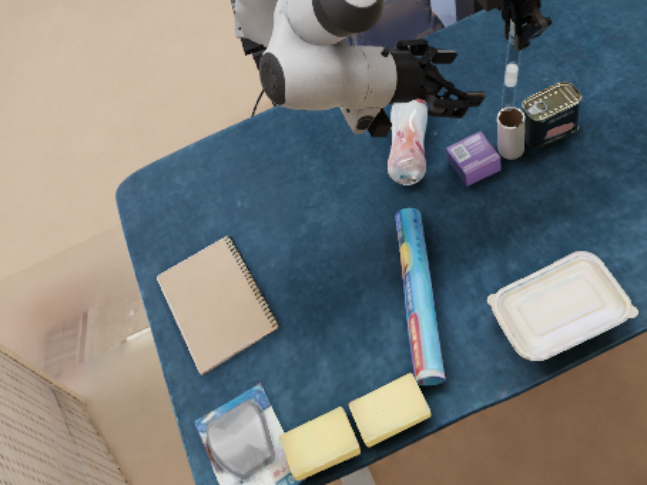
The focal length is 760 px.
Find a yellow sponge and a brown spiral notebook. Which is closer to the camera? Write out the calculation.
Yellow sponge: at (304, 458), depth ≈ 112.9 cm
Brown spiral notebook: at (227, 288), depth ≈ 134.7 cm
Comparison: 112.9 < 134.7
Answer: yellow sponge
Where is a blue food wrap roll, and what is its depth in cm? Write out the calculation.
Location: (413, 238)
Opposite edges: (405, 208), (430, 384)
Apparent size = √((430 - 405)² + (384 - 208)²) = 178 px
Actual size ≈ 29.4 cm
Distance from the camera = focal length · actual size / apparent size = 760 · 29.4 / 178 = 125.5 cm
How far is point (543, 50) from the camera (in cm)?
148.6
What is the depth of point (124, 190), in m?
1.54
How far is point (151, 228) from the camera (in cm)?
146.8
